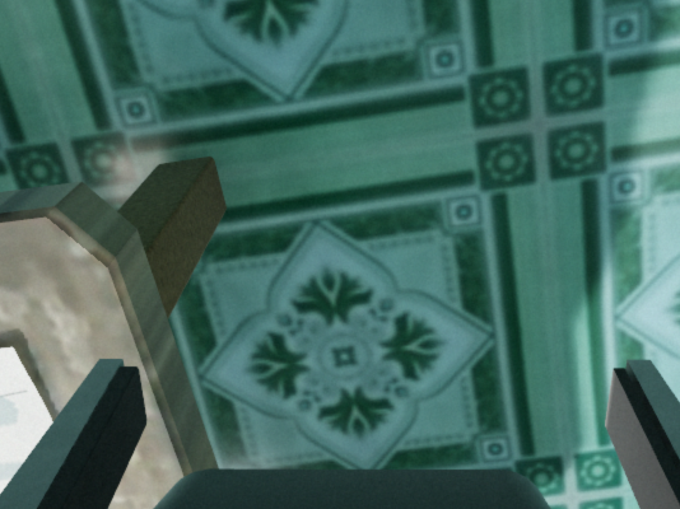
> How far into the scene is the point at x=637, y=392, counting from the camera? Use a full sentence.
The picture puts the point at x=637, y=392 at a depth of 12.6 centimeters.
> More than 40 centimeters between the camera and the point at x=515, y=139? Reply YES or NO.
YES
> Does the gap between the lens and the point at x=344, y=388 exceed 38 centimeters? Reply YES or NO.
YES
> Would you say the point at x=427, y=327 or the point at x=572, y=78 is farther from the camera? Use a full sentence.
Depth comparison of the point at x=427, y=327 and the point at x=572, y=78: the farther is the point at x=427, y=327.
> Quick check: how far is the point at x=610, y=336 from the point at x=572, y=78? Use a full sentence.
A string stretched from the point at x=610, y=336 to the point at x=572, y=78 would measure 19.5 centimeters.
